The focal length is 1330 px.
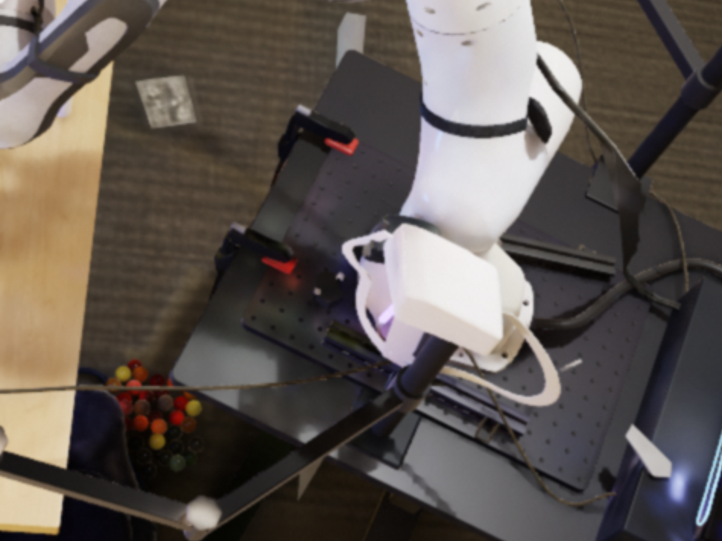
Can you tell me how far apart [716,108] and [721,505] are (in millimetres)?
1613

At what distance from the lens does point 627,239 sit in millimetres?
1543

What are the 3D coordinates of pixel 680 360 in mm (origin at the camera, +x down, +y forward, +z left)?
(108, 1596, -382)

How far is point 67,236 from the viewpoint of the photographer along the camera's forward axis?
63.92 inches

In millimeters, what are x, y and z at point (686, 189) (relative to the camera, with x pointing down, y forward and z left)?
(-172, 2814, -688)

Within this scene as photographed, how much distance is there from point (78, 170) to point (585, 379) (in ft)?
2.236

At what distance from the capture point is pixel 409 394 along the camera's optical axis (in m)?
1.430

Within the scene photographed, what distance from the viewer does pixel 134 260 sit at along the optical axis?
2448 millimetres

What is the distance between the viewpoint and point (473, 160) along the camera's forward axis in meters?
1.259

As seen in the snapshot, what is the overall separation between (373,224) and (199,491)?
32.07 inches

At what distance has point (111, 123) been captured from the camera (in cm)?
255.9

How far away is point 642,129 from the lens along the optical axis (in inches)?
112.41

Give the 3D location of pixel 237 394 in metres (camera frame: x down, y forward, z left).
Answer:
(0.143, 1.545, 0.142)

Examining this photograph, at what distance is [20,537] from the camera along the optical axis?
2006 millimetres

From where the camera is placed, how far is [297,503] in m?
2.323
